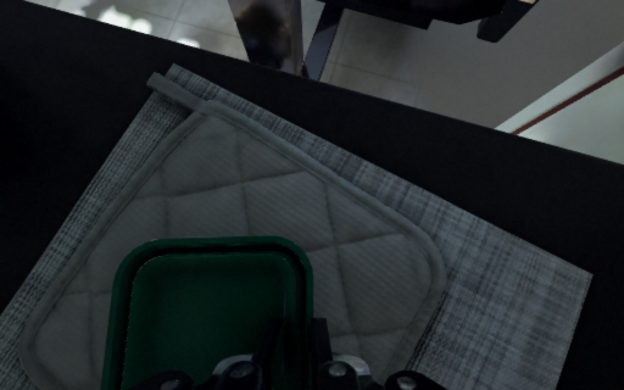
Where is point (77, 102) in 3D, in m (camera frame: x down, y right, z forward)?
(-0.069, -0.177, 0.218)

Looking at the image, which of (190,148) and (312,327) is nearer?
(312,327)

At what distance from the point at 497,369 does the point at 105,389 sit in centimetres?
21.2

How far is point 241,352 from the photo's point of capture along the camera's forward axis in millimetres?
130

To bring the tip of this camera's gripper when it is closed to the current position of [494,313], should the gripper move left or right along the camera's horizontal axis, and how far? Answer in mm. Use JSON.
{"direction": "right", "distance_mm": 123}

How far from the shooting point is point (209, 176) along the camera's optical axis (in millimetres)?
194

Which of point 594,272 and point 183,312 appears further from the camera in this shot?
point 594,272

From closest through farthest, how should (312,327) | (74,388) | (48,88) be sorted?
(312,327) → (74,388) → (48,88)

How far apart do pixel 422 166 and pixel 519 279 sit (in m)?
0.097

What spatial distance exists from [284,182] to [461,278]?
132 millimetres

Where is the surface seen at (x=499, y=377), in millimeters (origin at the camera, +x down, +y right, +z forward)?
(113, 116, 179)

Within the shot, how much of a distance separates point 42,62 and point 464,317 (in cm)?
35.9

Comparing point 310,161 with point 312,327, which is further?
point 310,161

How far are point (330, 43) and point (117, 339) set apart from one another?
0.990 meters

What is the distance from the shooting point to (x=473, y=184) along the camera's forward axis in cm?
20.4

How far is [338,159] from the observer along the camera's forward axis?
8.10 inches

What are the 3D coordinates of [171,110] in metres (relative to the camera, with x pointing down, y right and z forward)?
(-0.062, -0.103, 0.212)

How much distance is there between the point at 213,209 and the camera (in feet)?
0.619

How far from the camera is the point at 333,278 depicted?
0.592 ft

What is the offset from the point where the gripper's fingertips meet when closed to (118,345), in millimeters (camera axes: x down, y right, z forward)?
(3, -79, 0)

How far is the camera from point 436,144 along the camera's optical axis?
210 mm

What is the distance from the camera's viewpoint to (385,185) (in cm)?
20.1

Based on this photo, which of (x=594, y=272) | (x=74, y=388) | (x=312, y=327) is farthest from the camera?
(x=594, y=272)

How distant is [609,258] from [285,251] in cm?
22.0

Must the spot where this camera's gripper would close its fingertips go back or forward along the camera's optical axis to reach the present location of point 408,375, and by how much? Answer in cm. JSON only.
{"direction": "back", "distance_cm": 4.7}

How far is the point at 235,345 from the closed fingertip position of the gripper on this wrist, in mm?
28

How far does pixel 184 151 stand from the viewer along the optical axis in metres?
0.197
